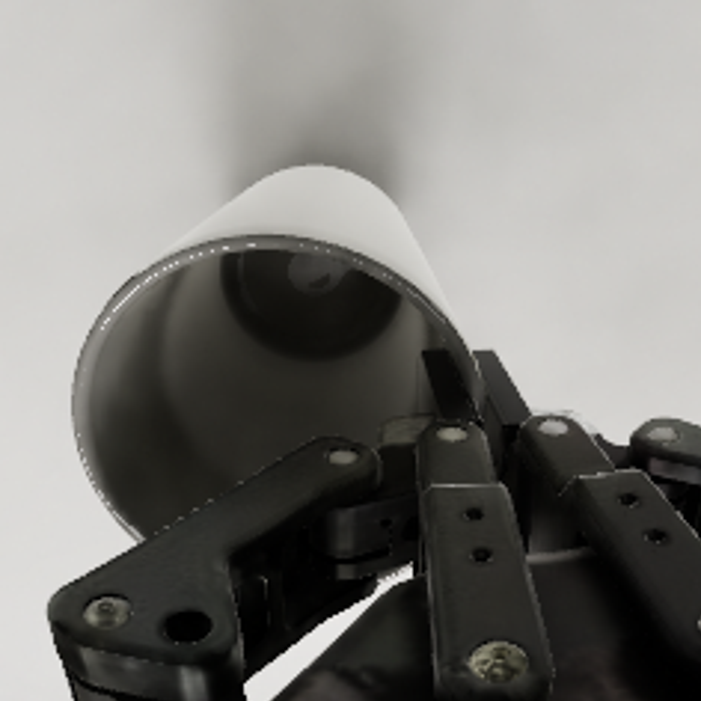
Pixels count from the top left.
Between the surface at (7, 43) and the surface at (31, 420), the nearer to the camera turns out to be the surface at (7, 43).
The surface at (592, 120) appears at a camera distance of two hundred seventy-five millimetres.
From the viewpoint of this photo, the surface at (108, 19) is two hundred sixty-four millimetres away.
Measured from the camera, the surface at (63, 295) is three hundred eight millimetres away.
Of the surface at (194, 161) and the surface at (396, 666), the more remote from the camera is the surface at (194, 161).
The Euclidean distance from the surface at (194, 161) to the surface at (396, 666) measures two hundred thirty-eight millimetres.
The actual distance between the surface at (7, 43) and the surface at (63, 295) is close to one hundred six millimetres.
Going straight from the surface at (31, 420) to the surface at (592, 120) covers two hundred seventy-one millimetres.
